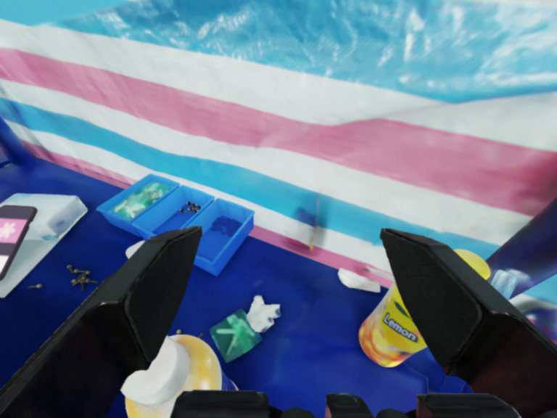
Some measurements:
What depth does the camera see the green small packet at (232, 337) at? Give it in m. 0.313 metres
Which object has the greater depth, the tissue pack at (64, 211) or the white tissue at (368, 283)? the tissue pack
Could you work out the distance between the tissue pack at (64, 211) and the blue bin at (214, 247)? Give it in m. 0.315 metres
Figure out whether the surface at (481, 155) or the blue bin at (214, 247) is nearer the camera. the surface at (481, 155)
